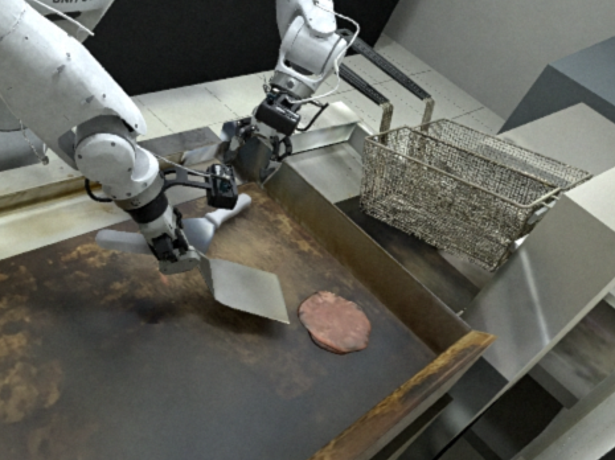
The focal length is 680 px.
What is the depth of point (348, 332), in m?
1.132
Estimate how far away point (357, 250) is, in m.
1.259
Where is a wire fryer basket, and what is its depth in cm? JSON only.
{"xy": [363, 89], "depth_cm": 138.3}
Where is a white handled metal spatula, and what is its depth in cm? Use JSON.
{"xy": [257, 287], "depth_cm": 109.7}
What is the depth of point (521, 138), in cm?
210.7
